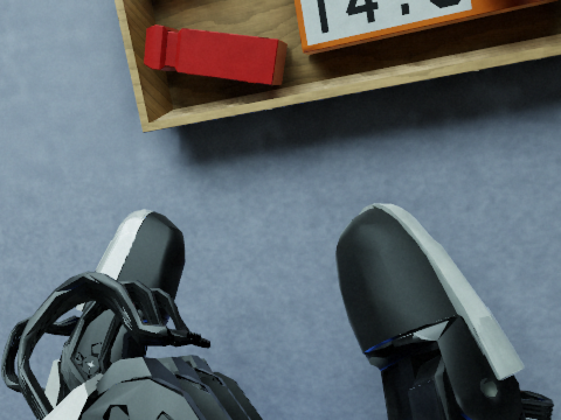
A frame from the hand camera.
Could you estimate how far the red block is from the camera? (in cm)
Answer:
17.2
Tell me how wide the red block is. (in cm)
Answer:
1.4
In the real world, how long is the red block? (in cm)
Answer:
4.6
